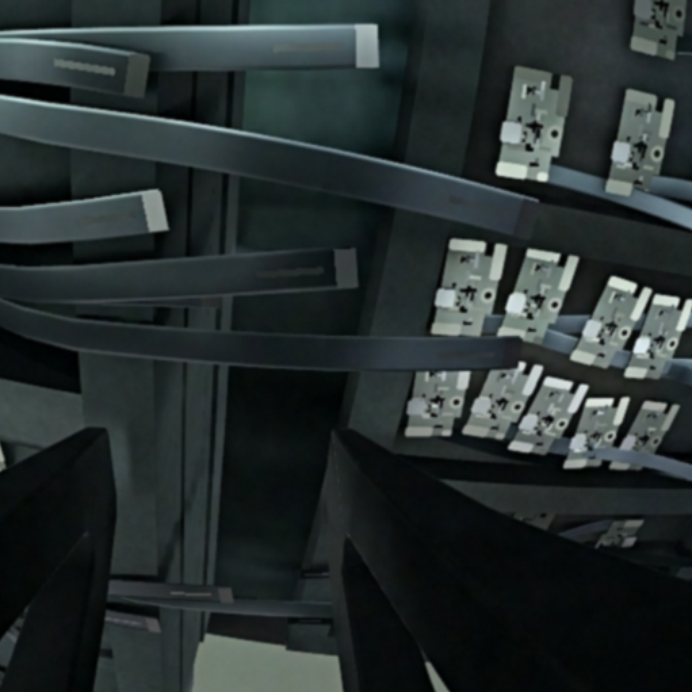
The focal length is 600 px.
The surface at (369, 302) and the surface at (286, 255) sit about 4.9 in from each other.
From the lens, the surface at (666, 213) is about 7.6 in away.
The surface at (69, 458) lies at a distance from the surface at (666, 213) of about 8.2 in.
